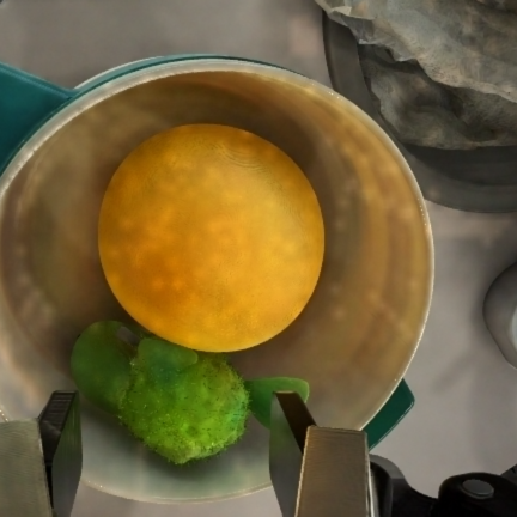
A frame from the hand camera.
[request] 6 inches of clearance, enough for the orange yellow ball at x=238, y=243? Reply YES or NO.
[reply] YES
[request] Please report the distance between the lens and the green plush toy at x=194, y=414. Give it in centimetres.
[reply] 18.0 centimetres
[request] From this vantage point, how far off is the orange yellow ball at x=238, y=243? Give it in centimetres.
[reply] 15.9 centimetres
